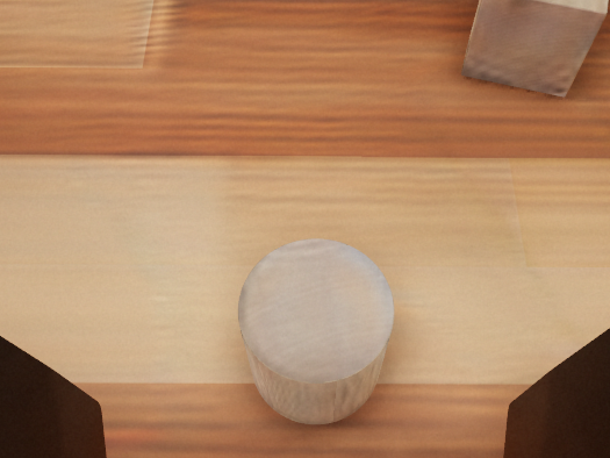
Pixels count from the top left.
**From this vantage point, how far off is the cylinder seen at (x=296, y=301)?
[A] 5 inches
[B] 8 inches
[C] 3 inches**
A

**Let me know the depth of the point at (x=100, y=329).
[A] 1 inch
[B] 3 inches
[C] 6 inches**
C

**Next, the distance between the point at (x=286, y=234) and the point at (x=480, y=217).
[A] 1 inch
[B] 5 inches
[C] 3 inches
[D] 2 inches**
D

